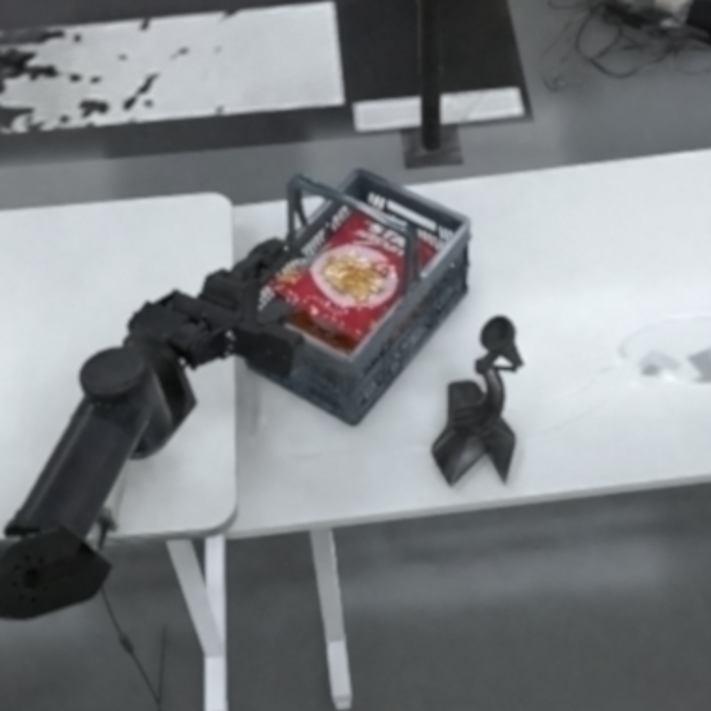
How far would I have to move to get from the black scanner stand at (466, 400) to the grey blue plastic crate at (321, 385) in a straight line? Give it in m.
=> 0.20 metres
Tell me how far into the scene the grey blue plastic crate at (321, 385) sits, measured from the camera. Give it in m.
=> 1.78 metres
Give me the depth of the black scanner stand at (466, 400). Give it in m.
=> 1.80 metres
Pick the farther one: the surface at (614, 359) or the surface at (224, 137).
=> The surface at (224, 137)
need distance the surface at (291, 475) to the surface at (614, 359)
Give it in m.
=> 0.49 metres
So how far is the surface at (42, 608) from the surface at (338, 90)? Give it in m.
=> 2.27 metres
